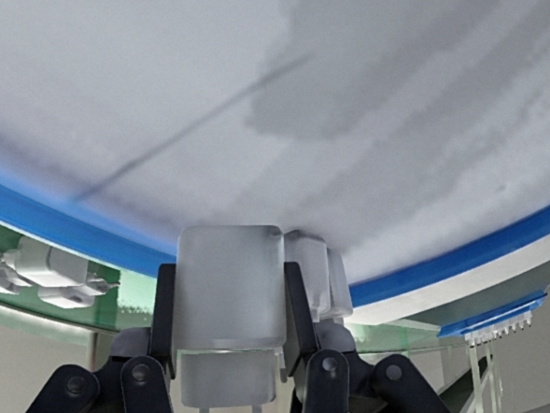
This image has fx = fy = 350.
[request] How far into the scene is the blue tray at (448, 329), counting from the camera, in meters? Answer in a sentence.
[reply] The blue tray at (448, 329) appears at a camera distance of 0.933 meters.
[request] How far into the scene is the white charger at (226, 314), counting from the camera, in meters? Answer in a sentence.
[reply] The white charger at (226, 314) appears at a camera distance of 0.111 meters.
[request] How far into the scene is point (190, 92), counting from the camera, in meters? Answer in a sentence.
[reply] Point (190, 92) appears at a camera distance of 0.102 meters.
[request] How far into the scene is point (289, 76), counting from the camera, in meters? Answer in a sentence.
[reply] Point (289, 76) appears at a camera distance of 0.102 meters.
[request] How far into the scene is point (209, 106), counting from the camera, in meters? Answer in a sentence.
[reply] Point (209, 106) appears at a camera distance of 0.109 meters.
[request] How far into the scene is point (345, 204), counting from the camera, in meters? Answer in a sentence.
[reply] Point (345, 204) appears at a camera distance of 0.178 meters.
